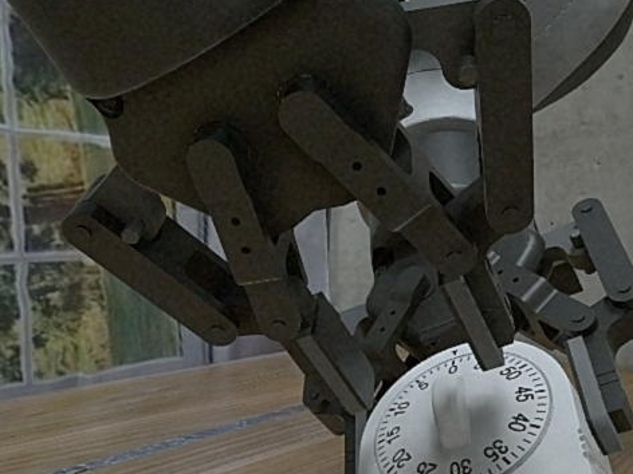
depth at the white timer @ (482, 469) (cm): 21.7
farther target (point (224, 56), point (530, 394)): point (530, 394)
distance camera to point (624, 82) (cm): 91.0
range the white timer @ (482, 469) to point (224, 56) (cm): 14.1
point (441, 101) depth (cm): 35.5
